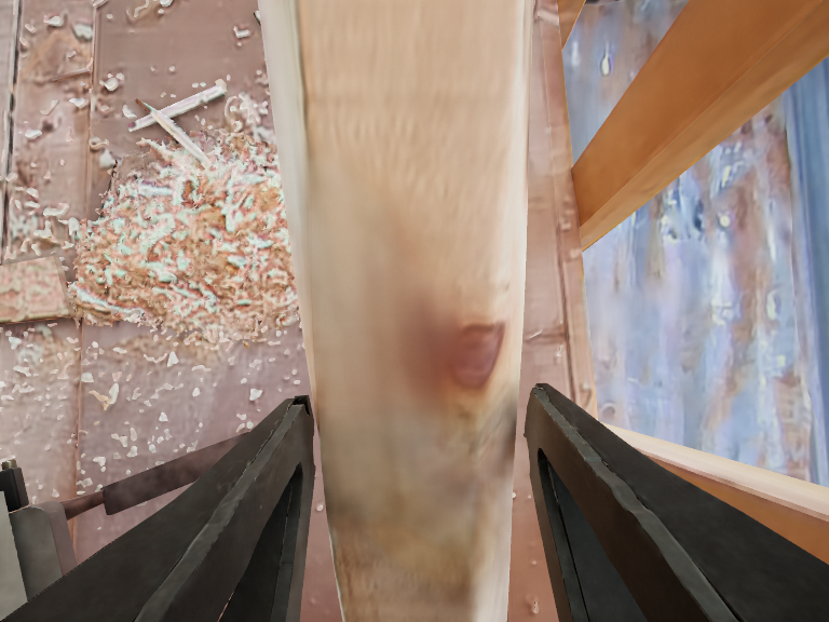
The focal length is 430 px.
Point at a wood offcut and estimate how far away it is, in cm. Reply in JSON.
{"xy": [31, 289], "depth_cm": 31.0}
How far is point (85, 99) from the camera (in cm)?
33.7
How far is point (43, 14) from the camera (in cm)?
34.6
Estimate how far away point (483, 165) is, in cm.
7.3
